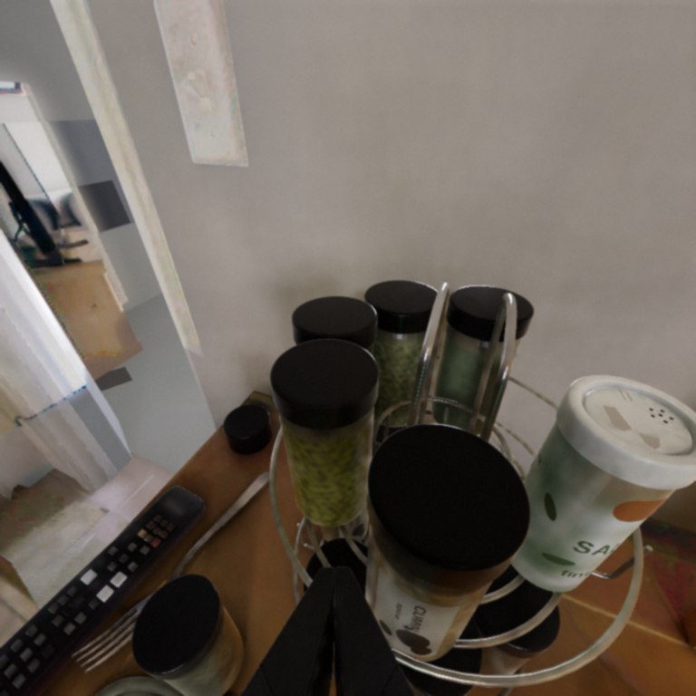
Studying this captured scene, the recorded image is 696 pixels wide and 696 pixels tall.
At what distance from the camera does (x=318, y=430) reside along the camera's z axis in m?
0.13

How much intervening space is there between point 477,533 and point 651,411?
8.1cm

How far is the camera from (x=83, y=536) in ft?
3.75

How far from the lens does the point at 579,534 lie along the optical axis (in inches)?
4.85

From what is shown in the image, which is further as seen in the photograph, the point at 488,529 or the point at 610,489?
the point at 610,489

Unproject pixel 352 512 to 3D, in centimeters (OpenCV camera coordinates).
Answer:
(0.3, 8.3, 16.8)

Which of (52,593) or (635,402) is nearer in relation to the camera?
(635,402)

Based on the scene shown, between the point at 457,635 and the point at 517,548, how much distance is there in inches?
2.52

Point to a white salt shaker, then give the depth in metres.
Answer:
(596,488), 0.110 metres

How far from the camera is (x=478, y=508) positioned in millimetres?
88

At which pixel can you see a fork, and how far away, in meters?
(197, 546), 0.288 meters

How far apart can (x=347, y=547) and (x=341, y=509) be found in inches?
2.16

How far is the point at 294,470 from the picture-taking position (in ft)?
0.51

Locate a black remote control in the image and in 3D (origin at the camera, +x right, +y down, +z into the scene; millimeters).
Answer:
(114, 584), at (-179, 181, 255)

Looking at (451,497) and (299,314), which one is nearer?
(451,497)

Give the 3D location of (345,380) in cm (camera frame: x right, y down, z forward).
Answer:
(-0.1, 1.3, 13.0)

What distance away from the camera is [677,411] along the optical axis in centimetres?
11.2

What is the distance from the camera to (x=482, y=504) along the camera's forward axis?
0.293 feet

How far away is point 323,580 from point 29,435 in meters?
1.64

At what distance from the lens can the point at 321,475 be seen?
0.473 ft
